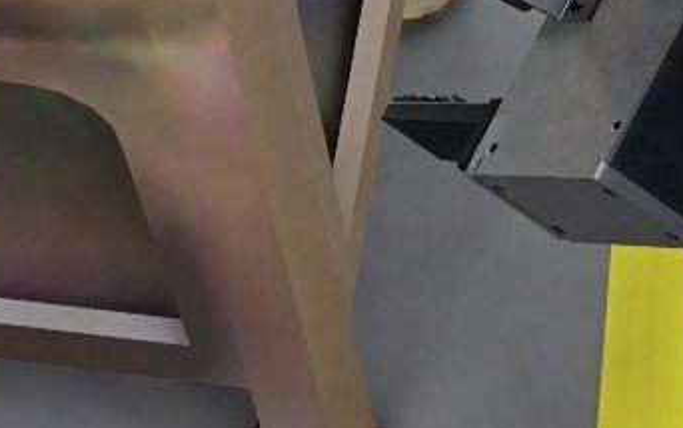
Depth estimate for pixel (454, 33), please. I need it in centimetres. No need to be exact.
Answer:
It's 237 cm away.
Depth estimate for pixel (116, 305), please. I need it in centimetres. No need to be exact.
Answer:
It's 215 cm away.
Depth estimate for pixel (56, 27), please. I need it in centimetres. No need to be exact.
Answer:
It's 190 cm away.
Depth estimate for pixel (514, 95), please. I need it in centimetres. No need to be exact.
Answer:
It's 138 cm away.
Depth estimate for pixel (282, 309), please. I need it in centimetres. No need to be exact.
Answer:
It's 208 cm away.
Depth estimate for pixel (410, 169), please. I need it in centimetres. No need to be exact.
Answer:
It's 233 cm away.
From where this photo was taken, how far away is pixel (98, 57)? I need it in centimetres. No need to be exact.
Answer:
I'd estimate 191 cm.
